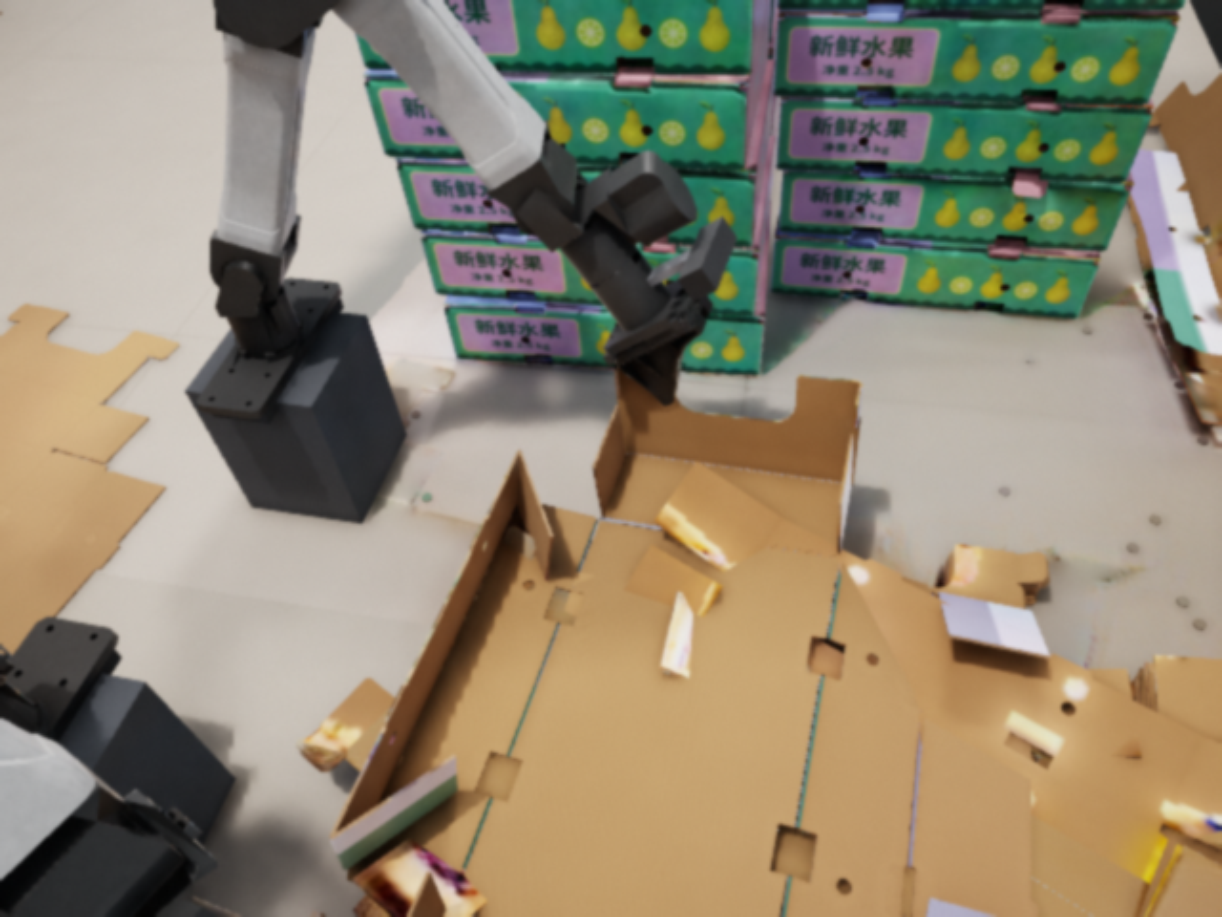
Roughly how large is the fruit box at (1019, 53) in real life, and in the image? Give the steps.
True span ≈ 39.8 cm
Endpoints: (775, 47), (1166, 58)
Span in the image = √((1166 - 775)² + (58 - 47)²) = 391 px
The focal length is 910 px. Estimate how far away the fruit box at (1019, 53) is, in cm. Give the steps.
Depth = focal length · true span / span in the image = 910 · 39.8 / 391 = 92.6 cm
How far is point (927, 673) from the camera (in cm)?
80.7
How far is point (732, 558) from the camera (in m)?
0.891
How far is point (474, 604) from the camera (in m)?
0.881
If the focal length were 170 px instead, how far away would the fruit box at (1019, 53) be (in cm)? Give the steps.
Depth = focal length · true span / span in the image = 170 · 39.8 / 391 = 17.3 cm
